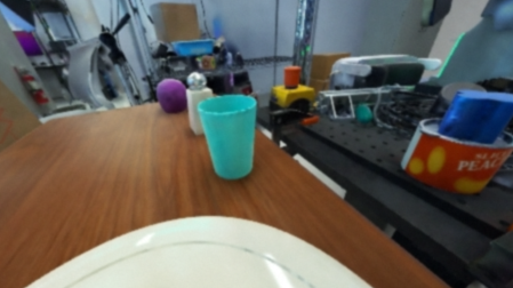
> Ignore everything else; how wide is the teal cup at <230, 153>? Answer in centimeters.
~4.1 centimetres
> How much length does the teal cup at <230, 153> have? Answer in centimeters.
~7.8 centimetres
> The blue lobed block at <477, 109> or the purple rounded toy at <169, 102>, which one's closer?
The blue lobed block
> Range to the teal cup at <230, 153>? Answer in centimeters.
~14.5 centimetres
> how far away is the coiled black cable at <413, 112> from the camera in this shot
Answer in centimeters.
~27.4 centimetres
